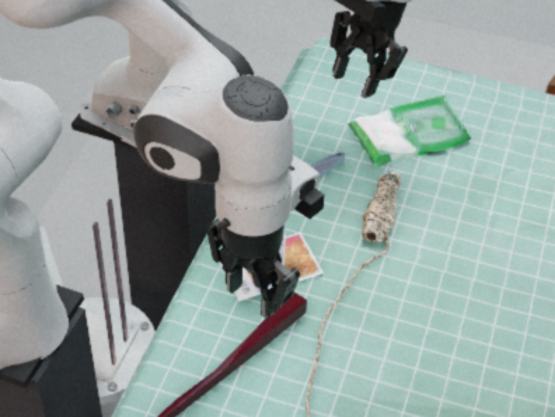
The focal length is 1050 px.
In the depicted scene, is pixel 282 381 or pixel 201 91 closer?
pixel 201 91

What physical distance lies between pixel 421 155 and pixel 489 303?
1.079ft

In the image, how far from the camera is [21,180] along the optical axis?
1292 mm

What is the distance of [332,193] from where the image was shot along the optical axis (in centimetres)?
174.6

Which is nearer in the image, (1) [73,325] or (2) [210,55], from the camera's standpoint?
(2) [210,55]

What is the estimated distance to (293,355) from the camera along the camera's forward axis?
1516 mm

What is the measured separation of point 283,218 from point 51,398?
1.781 ft

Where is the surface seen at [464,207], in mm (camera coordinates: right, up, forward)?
(308, 2, 1731)

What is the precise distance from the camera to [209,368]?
1497mm

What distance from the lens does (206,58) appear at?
119.3 cm

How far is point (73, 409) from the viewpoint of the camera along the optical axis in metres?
1.637

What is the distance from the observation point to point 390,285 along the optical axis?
1.612m

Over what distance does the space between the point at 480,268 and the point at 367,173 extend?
0.263 metres

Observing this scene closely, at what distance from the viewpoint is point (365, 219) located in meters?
1.679

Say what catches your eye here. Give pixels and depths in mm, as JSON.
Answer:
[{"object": "long dark red bar", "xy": [248, 346], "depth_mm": 1495}]

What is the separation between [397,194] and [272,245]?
1.822 ft

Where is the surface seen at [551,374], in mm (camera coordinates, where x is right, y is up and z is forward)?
(389, -235, 1505)

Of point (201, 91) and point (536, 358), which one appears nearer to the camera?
point (201, 91)
